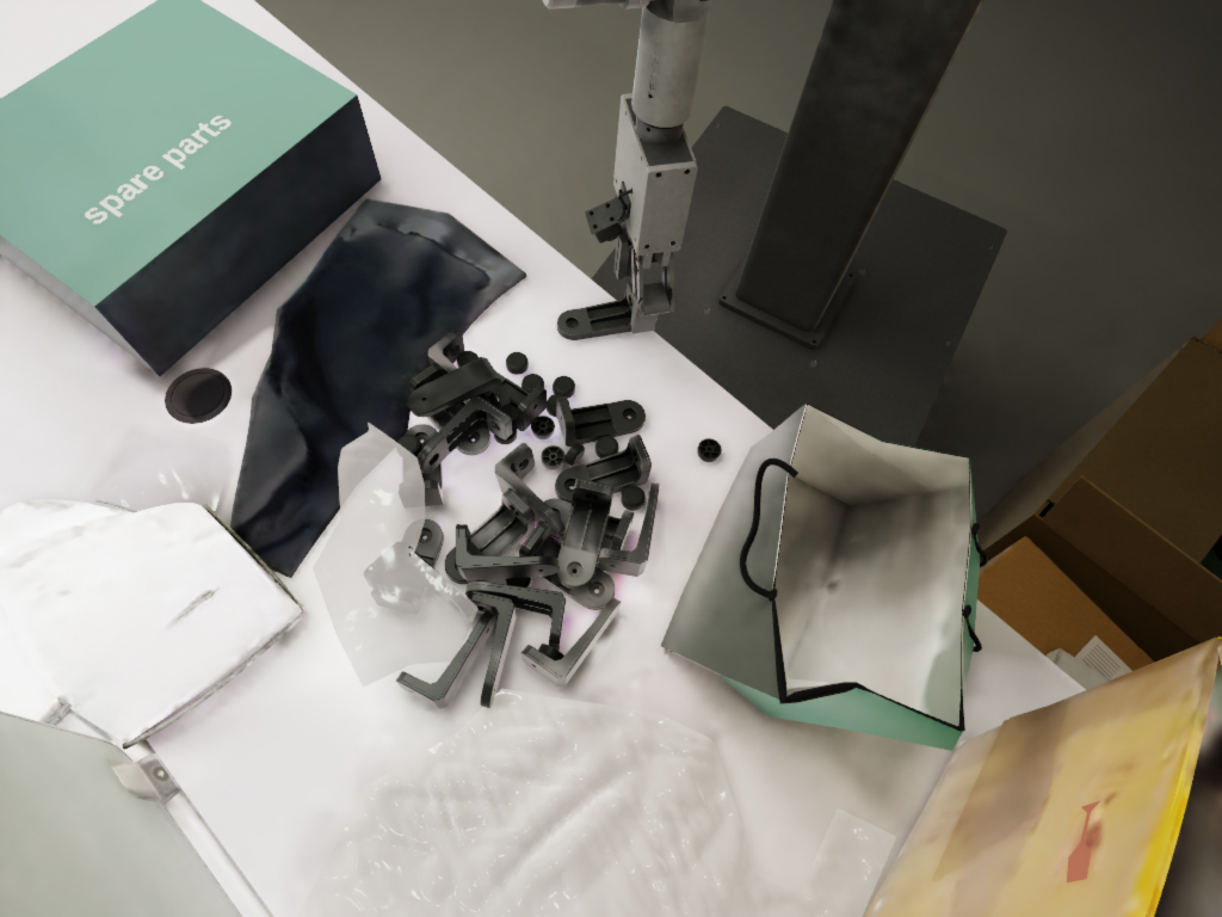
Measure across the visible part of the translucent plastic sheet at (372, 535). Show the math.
Actual size ≈ 19.2 cm
Edges: (340, 456), (424, 663)
Size in pixels = √((424 - 340)² + (663 - 456)²) = 223 px
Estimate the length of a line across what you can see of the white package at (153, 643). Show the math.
Actual size ≈ 18.3 cm
Edges: (153, 507), (153, 735)
Size in pixels = 735 - 507 = 228 px
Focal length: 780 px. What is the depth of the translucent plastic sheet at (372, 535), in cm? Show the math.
Distance = focal length · actual size / size in pixels = 780 · 19.2 / 223 = 67.2 cm
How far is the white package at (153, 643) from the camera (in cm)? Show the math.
Distance = focal length · actual size / size in pixels = 780 · 18.3 / 228 = 62.6 cm
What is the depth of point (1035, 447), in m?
1.677
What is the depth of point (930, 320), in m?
1.280
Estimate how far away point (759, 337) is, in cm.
123.8
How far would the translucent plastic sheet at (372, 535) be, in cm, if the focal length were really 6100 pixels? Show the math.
Distance = focal length · actual size / size in pixels = 6100 · 19.2 / 223 = 525.2 cm
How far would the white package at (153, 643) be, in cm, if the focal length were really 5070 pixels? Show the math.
Distance = focal length · actual size / size in pixels = 5070 · 18.3 / 228 = 406.9 cm
